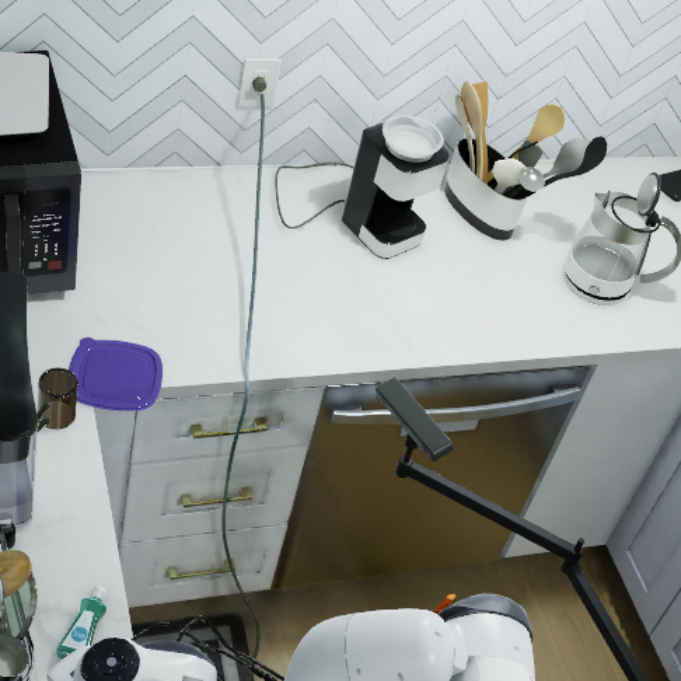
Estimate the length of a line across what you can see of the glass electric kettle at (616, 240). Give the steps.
Physical size: about 24.6 cm
Edge pixels: (564, 260), (670, 221)
Size in pixels = sqrt((670 - 564)^2 + (260 - 221)^2) = 113 px
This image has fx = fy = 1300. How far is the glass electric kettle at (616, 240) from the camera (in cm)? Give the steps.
Distance from the camera = focal length * physical size / size in pixels = 1300 * 24.6 / 113 = 283.0 cm
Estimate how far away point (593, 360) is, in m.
2.747
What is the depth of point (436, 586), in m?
3.368
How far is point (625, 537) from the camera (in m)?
3.259
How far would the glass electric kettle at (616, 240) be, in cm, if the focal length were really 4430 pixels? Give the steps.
Distance from the camera = focal length * physical size / size in pixels = 4430 * 24.6 / 113 = 964.4 cm
